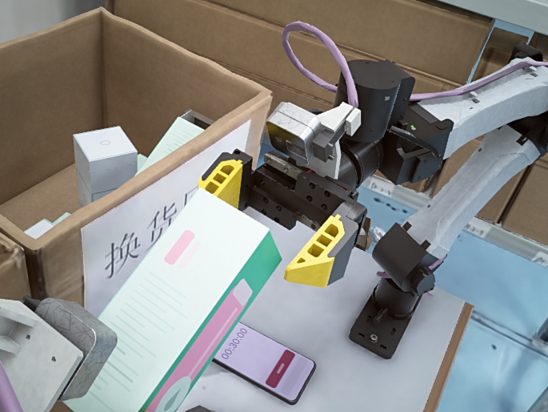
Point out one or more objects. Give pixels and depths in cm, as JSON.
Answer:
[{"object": "phone", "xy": [236, 354], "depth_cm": 77.7}]

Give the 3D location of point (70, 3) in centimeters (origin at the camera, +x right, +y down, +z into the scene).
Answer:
(-55.9, -55.6, 155.4)

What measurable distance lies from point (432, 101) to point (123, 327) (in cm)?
41.9

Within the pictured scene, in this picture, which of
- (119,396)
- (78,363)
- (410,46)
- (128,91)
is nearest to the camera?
(78,363)

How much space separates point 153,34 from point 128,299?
56.8 cm

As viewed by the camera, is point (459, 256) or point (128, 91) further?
point (459, 256)

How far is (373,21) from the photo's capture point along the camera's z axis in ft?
3.953

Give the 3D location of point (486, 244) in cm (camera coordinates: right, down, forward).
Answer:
(83.3, 15.2, 221.8)

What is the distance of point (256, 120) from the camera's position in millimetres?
790

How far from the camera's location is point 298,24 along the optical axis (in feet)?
1.758

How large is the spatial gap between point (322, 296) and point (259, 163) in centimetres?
154.6

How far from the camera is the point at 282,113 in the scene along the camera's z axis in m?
0.465

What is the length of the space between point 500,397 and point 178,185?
4.631 ft

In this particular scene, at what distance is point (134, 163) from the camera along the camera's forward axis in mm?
785

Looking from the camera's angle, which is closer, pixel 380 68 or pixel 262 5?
pixel 380 68

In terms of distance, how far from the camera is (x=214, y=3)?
1.340 meters

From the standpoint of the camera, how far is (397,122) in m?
0.566

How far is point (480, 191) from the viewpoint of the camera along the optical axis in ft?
2.465
